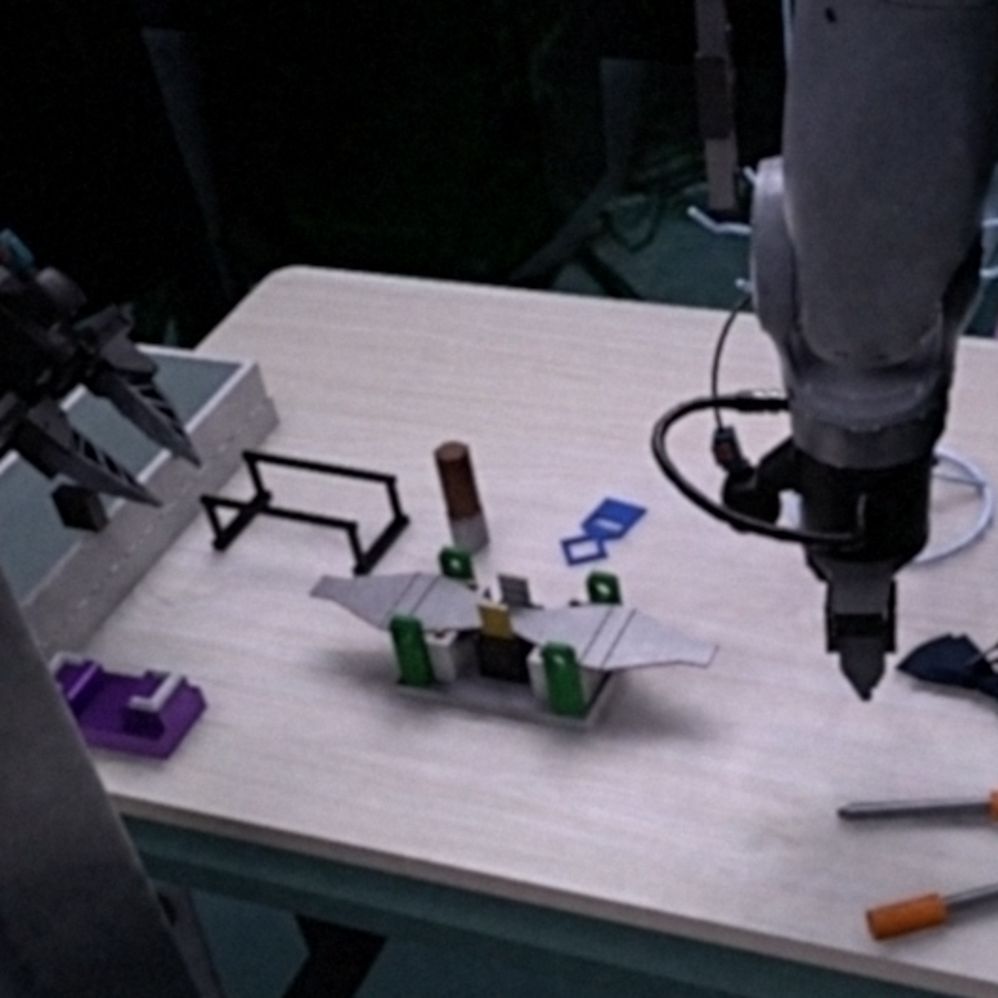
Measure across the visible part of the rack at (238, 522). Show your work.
True span ~ 14.1 cm
Opposite edges: (199, 495), (405, 530)
Span in pixels = sqrt((405 - 199)**2 + (530 - 495)**2) = 209 px
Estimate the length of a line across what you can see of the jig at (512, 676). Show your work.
True span ~ 13.4 cm
Opposite edges: (394, 654), (608, 695)
Span in pixels = sqrt((608 - 394)**2 + (695 - 654)**2) = 218 px
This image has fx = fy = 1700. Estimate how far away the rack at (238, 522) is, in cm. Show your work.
Distance from the camera = focal length * true span / span in pixels = 1700 * 14.1 / 209 = 114.7 cm
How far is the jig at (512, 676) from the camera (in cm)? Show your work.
Distance from the camera = focal length * true span / span in pixels = 1700 * 13.4 / 218 = 104.5 cm
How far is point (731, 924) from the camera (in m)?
0.915
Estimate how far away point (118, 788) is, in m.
1.031
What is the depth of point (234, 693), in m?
1.085
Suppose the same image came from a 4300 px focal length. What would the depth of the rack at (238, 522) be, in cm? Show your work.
Distance from the camera = focal length * true span / span in pixels = 4300 * 14.1 / 209 = 290.1 cm
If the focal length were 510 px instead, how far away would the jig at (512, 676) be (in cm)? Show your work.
Distance from the camera = focal length * true span / span in pixels = 510 * 13.4 / 218 = 31.3 cm
